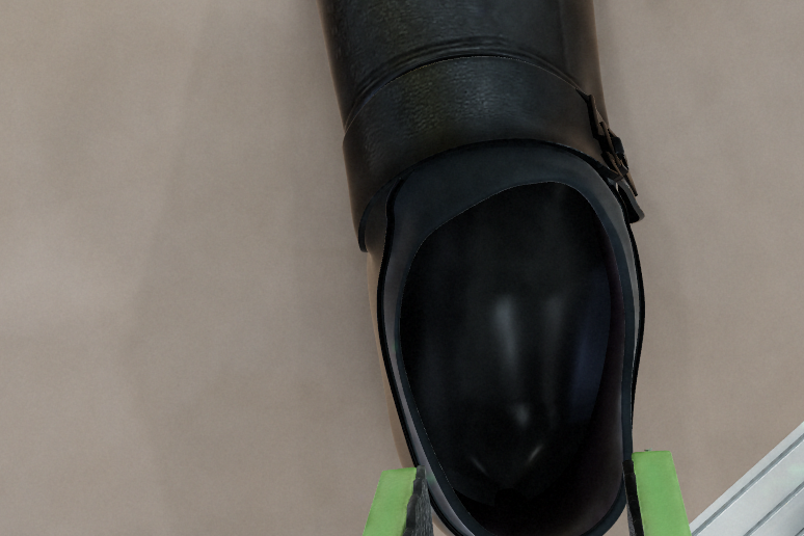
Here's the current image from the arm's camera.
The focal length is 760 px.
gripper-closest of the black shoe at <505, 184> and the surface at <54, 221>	the black shoe at <505, 184>
